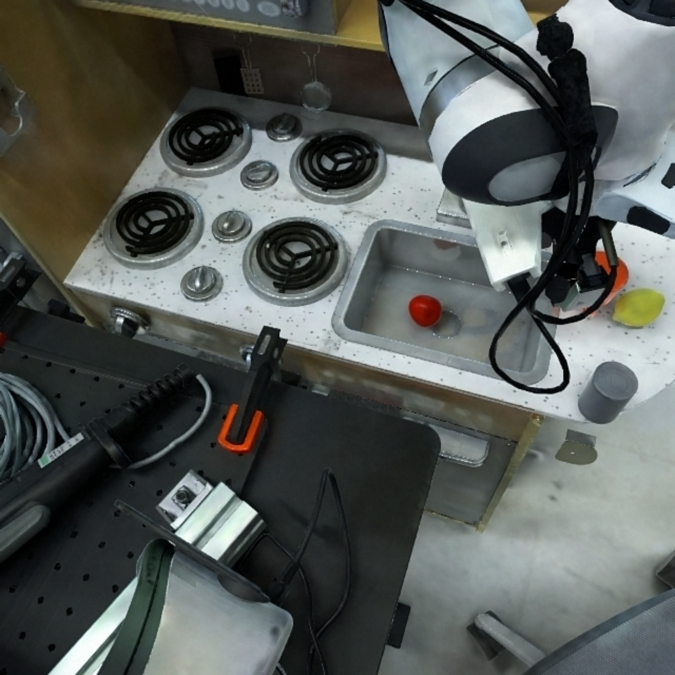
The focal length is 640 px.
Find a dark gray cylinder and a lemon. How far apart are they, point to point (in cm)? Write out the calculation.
Dark gray cylinder: pixel (594, 403), depth ≈ 64.4 cm
Lemon: pixel (648, 303), depth ≈ 69.7 cm
Difference in the image plane ≈ 13.2 cm
Depth difference = 69.7 − 64.4 = 5.3 cm
Straight-line distance = √(difference in the image plane² + depth difference²) = √(13.2² + 5.3²) = 14.2 cm
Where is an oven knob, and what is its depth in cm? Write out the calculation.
Pixel: (124, 322)
Opposite edges: (113, 321), (145, 331)
Apparent span = √((145 − 113)² + (331 − 321)²) = 34 px
Actual span ≈ 4.3 cm
Distance from the camera = focal length × actual span ÷ apparent span = 640 × 4.3 ÷ 34 = 80.9 cm
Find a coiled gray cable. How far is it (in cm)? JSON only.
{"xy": [13, 426], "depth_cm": 51.8}
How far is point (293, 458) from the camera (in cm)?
52.9
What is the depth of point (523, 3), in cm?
63.9
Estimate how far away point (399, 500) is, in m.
0.505
